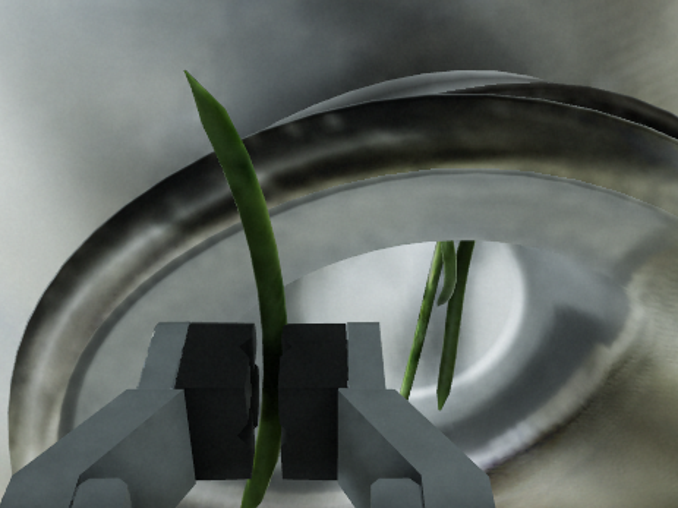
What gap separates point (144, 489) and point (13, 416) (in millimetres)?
118

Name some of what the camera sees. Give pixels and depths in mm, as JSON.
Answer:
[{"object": "untrimmed green bean", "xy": [271, 274], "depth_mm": 116}]

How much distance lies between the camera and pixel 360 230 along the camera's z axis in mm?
195

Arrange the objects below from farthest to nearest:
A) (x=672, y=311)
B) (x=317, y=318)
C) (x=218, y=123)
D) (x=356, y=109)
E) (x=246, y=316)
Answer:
1. (x=317, y=318)
2. (x=246, y=316)
3. (x=672, y=311)
4. (x=356, y=109)
5. (x=218, y=123)

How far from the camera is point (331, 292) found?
0.955 ft

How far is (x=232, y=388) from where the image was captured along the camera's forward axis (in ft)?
0.360

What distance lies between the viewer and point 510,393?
0.939 feet

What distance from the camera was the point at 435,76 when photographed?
203 millimetres

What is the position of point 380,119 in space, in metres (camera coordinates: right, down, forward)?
(0.008, -0.027, 0.165)

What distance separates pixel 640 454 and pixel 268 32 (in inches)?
6.80

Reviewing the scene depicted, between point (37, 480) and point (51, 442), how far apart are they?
0.405 feet

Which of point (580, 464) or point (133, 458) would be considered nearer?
point (133, 458)

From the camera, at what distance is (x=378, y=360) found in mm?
114

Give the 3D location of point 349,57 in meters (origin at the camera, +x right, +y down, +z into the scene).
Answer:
(0.003, -0.061, 0.261)

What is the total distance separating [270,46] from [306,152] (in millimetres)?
102

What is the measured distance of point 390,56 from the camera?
0.860ft

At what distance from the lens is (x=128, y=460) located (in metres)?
0.102

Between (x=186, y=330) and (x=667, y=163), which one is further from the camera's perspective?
(x=667, y=163)
